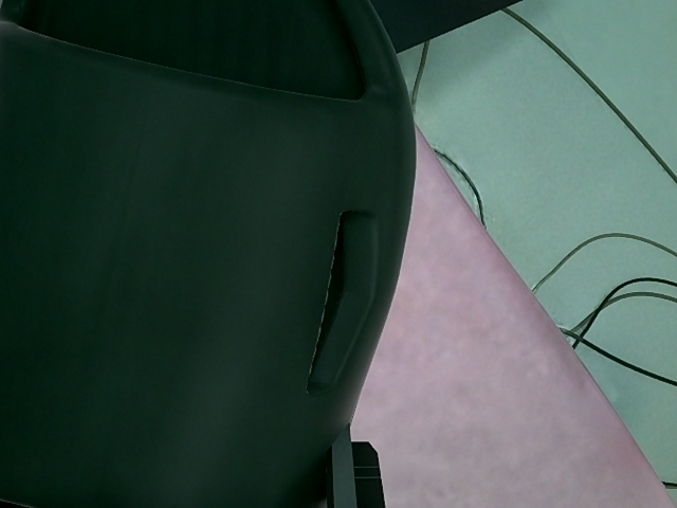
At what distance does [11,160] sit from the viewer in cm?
13.5

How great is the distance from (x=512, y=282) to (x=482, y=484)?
0.110 meters

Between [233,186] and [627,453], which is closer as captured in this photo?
[233,186]

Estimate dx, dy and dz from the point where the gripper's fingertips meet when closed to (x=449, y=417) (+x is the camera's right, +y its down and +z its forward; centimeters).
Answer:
(7.1, 2.7, 16.2)

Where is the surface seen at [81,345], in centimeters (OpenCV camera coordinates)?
(-5.1, 1.8, 12.7)

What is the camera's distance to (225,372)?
135 mm

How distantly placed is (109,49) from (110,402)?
89 mm

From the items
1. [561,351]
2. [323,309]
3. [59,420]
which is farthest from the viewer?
[561,351]

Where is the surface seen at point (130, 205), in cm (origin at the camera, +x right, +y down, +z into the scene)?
(-4.2, -1.0, 13.1)

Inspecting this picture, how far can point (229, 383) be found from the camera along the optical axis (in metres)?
0.136

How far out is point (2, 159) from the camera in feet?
0.446

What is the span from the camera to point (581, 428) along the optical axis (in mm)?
357

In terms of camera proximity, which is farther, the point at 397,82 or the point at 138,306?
the point at 397,82

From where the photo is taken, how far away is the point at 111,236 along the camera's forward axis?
0.427ft

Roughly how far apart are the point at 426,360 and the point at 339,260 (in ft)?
0.554

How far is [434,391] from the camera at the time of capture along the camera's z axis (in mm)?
333

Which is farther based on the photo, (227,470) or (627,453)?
(627,453)

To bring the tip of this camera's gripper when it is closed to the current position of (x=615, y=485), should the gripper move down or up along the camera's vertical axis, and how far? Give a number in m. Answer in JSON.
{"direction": "down", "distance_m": 0.073}

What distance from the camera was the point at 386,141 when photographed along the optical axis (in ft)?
0.512

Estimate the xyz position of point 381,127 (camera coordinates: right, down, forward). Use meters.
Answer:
(0.010, -0.030, 0.154)

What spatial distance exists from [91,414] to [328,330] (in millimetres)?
58

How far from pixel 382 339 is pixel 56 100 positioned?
21.7 cm

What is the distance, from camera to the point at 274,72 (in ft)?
0.535

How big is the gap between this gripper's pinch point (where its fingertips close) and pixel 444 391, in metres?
0.174

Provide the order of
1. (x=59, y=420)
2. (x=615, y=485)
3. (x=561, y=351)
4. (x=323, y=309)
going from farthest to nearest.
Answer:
(x=615, y=485) → (x=561, y=351) → (x=323, y=309) → (x=59, y=420)

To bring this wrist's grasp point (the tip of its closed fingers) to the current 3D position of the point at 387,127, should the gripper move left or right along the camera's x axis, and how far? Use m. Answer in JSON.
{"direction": "right", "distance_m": 0.025}
